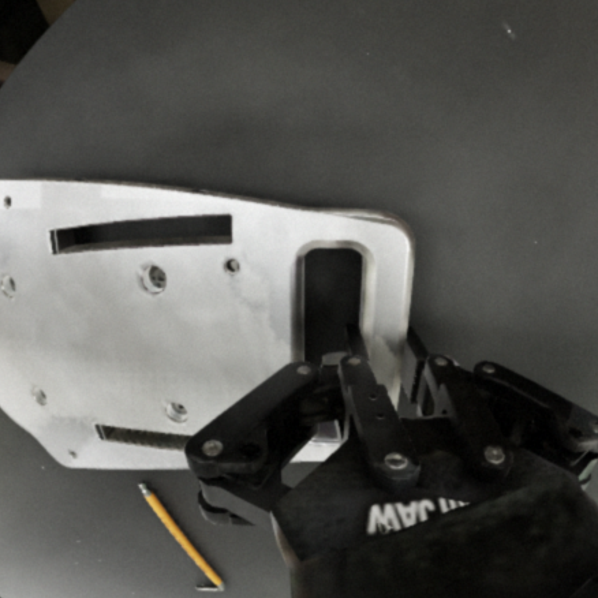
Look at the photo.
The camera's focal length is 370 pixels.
For pixel (522,283) and pixel (388,96), whose distance to the camera is larger? pixel (522,283)
Estimate depth: the silver metal plate at (93,378). [centimetres] 17.5 centimetres
Check whether pixel (553,112) lies at a greater depth than pixel (81,236). Write 1 for yes and 0 for no. 0
what depth is pixel (18,324) at
[centimetres] 16.9 centimetres
